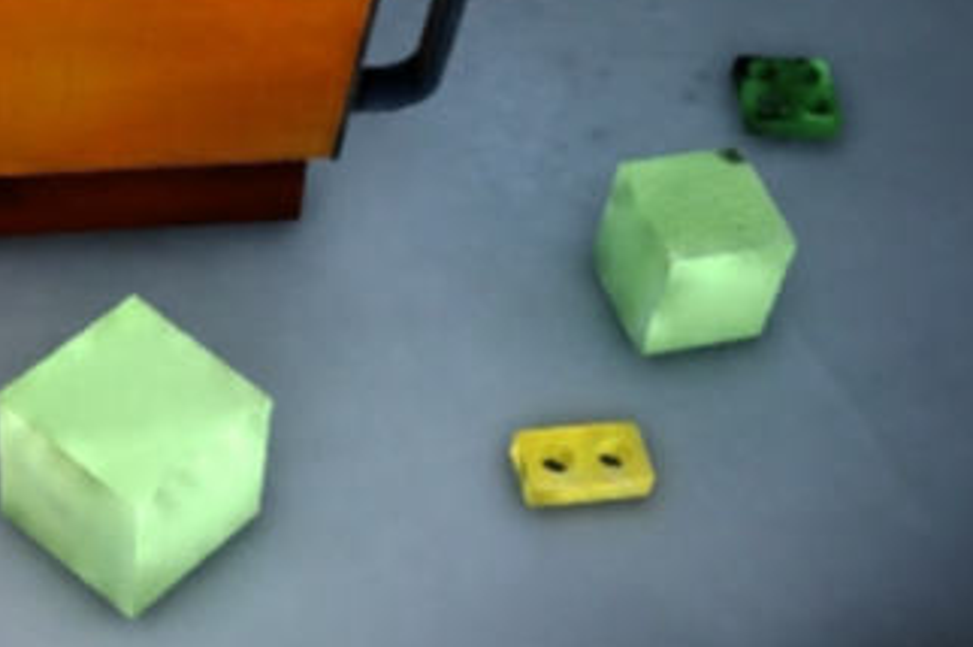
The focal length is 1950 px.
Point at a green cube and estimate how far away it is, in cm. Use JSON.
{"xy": [116, 482], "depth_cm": 57.4}
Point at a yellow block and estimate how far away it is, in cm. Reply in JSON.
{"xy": [530, 448], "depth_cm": 67.0}
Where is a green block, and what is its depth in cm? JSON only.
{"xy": [690, 225], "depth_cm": 69.1}
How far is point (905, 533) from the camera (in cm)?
68.4
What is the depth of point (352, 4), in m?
0.59
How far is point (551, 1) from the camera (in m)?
0.84
